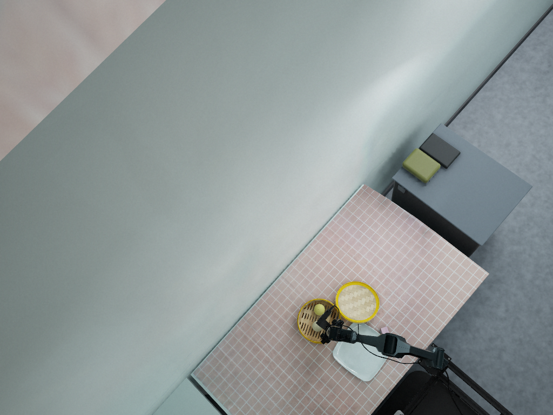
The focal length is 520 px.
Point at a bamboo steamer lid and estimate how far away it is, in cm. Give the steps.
Position in the image: (355, 305)
Edge pixels: (335, 302), (379, 302)
Span in pixels = 379 - 335 = 44 px
True span: about 22.5 cm
Depth = focal length * true span / span in pixels = 520 * 22.5 / 44 = 265.9 cm
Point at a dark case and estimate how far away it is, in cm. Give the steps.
Position in the image: (433, 146)
Edge pixels: (425, 140), (453, 160)
Span in pixels = sqrt((453 - 425)^2 + (160 - 140)^2) = 34 px
True span: about 19.1 cm
Depth = focal length * true span / span in pixels = 520 * 19.1 / 34 = 292.1 cm
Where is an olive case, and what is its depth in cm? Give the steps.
Position in the image: (414, 162)
Edge pixels: (408, 156), (433, 175)
Span in pixels = sqrt((433 - 408)^2 + (175 - 156)^2) = 31 px
True span: about 16.9 cm
Depth = focal length * true span / span in pixels = 520 * 16.9 / 31 = 283.5 cm
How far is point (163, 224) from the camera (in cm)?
143.5
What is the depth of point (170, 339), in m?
2.12
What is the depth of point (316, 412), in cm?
254.3
